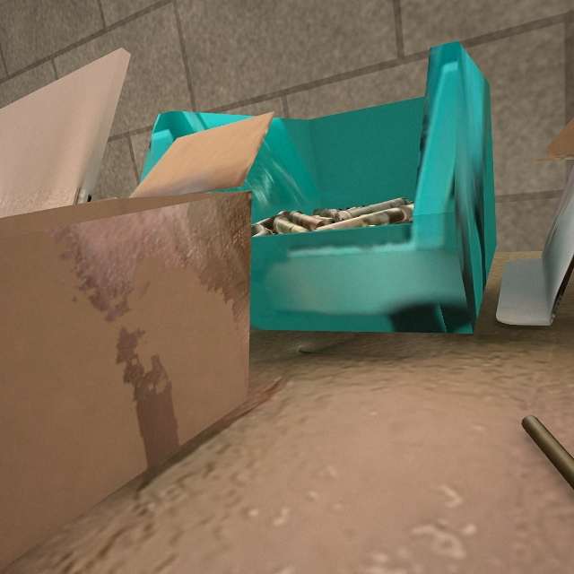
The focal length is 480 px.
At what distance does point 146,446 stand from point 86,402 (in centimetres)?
2.8

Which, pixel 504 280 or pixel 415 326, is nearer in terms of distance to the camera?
pixel 415 326

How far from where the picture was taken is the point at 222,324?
0.168m

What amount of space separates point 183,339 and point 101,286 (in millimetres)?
35

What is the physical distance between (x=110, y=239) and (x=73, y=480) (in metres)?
0.066

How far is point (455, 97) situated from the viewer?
0.186 m

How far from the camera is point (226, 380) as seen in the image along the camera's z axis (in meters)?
0.173

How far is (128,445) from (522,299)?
0.651 feet

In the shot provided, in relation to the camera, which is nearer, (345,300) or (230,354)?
(230,354)

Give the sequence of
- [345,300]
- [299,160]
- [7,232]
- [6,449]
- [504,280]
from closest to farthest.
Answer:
[6,449], [7,232], [345,300], [504,280], [299,160]

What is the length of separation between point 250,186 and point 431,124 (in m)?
0.162

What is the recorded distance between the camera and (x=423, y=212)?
0.175 metres

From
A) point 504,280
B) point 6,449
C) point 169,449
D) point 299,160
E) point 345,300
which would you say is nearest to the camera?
point 6,449

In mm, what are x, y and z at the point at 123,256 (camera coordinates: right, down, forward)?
(-45, -9, 132)

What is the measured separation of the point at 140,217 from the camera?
0.442 feet

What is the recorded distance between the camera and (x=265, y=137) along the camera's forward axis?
1.153 ft

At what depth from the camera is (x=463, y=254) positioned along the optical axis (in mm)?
191

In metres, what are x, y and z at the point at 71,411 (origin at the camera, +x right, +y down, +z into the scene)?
(-0.057, 0.033, 0.126)

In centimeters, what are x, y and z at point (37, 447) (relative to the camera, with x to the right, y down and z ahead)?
(-6.2, 4.0, 11.9)

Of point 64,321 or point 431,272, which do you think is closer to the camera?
point 64,321

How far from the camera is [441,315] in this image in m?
0.210

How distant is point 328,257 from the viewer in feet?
0.647
